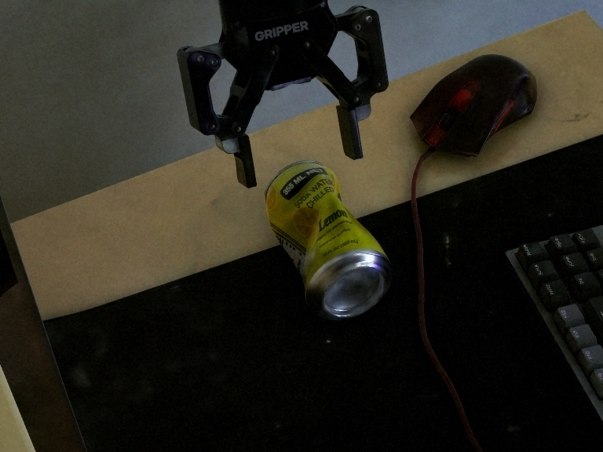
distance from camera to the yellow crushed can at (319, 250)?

About 1.13 m.

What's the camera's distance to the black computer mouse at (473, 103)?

About 1.26 m.

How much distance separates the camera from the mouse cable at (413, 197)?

About 1.24 m.

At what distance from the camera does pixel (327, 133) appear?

About 1.30 m.

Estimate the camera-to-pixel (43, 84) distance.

About 1.62 m.

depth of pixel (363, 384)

About 1.13 m.

